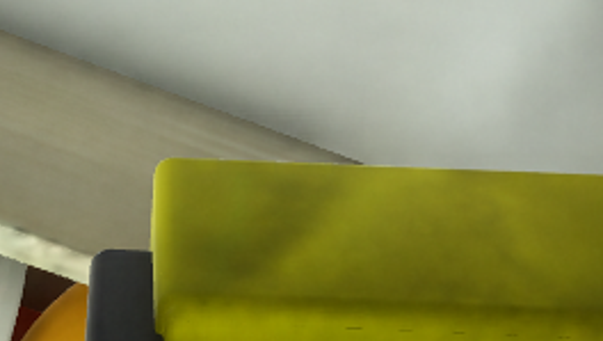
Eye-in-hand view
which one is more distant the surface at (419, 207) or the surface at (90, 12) The surface at (90, 12)
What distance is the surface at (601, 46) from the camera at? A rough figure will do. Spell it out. Twenty-seven centimetres
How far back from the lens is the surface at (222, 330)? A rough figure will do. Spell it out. Fourteen centimetres
